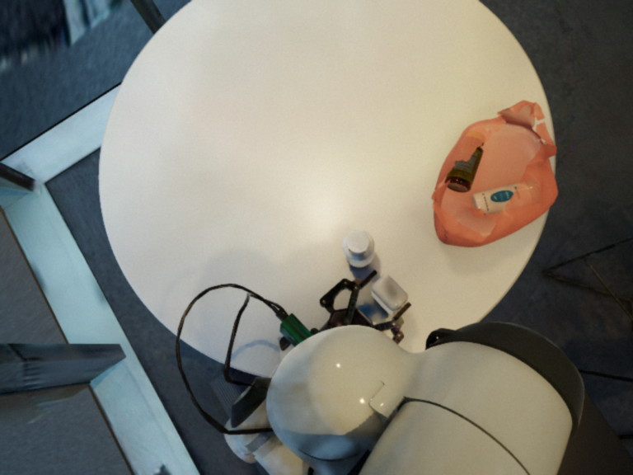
[request] i need the depth for the orange plastic bag near x=534, y=177
In centimeters, please.
[reply] From the look of it, the orange plastic bag near x=534, y=177 is 81.1 centimeters from the camera.
[request] how far between the spot at x=227, y=377 and the orange plastic bag near x=534, y=177
In centimeters, please.
[reply] Measured point to point, the spot at x=227, y=377 and the orange plastic bag near x=534, y=177 are 58.0 centimeters apart.
[request] I want to know how far the spot at x=493, y=17 is from the spot at x=542, y=409. In centimeters, please.
[reply] distance from the spot at x=493, y=17 to the spot at x=542, y=409 is roughly 90.2 centimeters
[request] Estimate depth: the spot at x=257, y=82. In centimeters, please.
[reply] The camera is separated from the spot at x=257, y=82 by 102.7 centimeters.
[request] The spot at x=227, y=377 further away than the spot at x=542, y=409?
[reply] Yes
[request] How far apart, point to point, are the spot at x=199, y=176 and the spot at x=7, y=387 (centimeters)?
[reply] Between the spot at x=199, y=176 and the spot at x=7, y=387, the distance is 104.5 centimeters.
[request] I'd like the distance from the camera to the spot at x=7, y=387. In centimeters, please.
[reply] The depth at the spot at x=7, y=387 is 149.8 centimeters.
